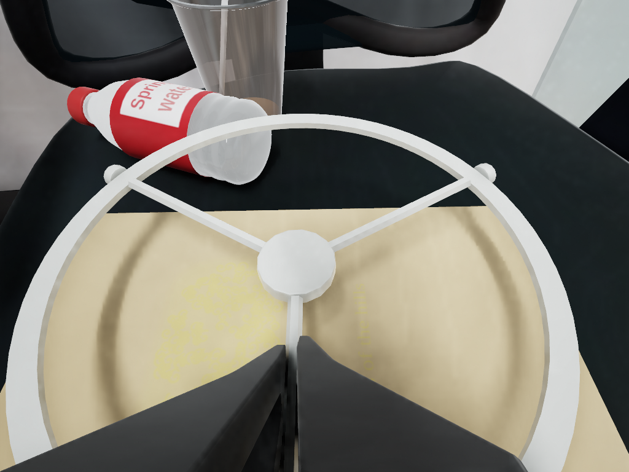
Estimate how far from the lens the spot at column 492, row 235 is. About 0.172 m
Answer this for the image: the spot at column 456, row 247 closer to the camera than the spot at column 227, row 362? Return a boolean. False
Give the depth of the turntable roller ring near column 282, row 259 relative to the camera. About 0.121 m
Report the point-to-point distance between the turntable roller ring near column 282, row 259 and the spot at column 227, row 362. About 0.050 m
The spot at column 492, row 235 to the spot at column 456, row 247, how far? About 0.021 m
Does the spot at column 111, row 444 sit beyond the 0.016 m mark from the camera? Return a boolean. True
